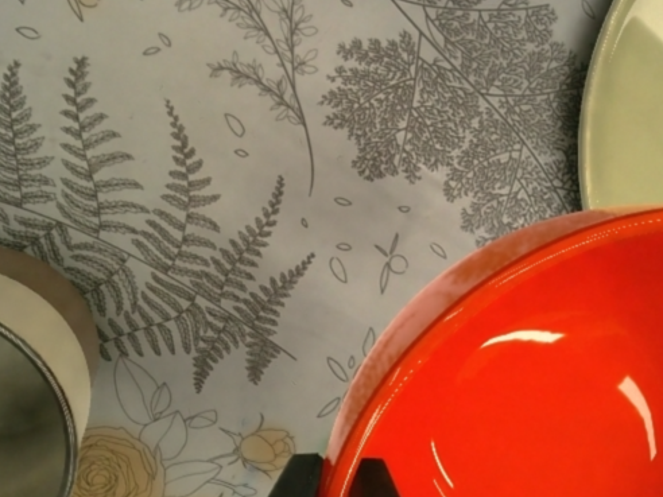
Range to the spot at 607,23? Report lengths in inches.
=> 10.7 inches.
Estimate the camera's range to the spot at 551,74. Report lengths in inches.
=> 11.3 inches.
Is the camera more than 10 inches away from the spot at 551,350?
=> No.
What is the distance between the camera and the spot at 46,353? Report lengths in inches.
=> 7.9 inches.
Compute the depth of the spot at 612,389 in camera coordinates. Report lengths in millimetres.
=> 180 millimetres.
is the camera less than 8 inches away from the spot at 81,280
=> No.
